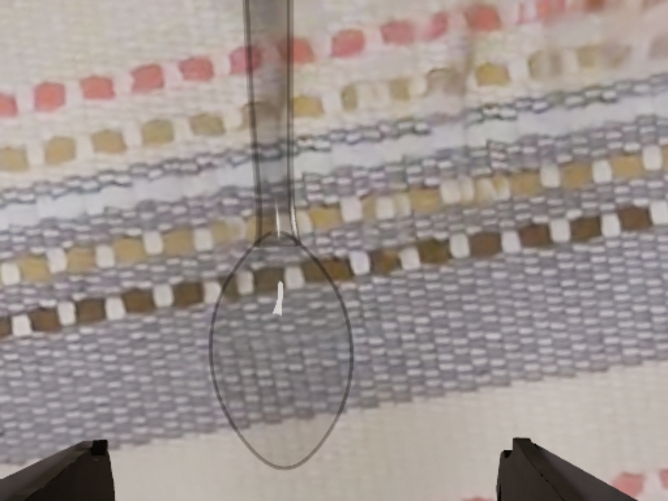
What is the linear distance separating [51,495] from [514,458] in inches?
2.62

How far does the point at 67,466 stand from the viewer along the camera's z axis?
0.10m

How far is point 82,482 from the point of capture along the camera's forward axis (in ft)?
0.36

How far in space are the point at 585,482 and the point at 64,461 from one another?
0.07m

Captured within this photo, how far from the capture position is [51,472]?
0.10 m

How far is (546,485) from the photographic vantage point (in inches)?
3.90

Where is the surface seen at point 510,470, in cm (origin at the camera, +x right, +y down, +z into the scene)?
(2.8, 3.4, 11.8)

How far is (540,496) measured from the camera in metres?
0.10

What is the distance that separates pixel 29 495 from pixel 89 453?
0.068ft

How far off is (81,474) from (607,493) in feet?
0.24

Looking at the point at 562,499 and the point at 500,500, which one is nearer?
the point at 562,499

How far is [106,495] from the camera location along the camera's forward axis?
0.398 ft

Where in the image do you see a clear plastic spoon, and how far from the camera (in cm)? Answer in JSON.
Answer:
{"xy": [273, 279], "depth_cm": 20.4}

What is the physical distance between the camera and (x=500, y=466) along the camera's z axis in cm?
12.6

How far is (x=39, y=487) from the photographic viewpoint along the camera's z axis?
9.6cm

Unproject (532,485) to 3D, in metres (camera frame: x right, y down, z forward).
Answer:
(0.028, 0.033, 0.105)

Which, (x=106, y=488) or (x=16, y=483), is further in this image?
(x=106, y=488)
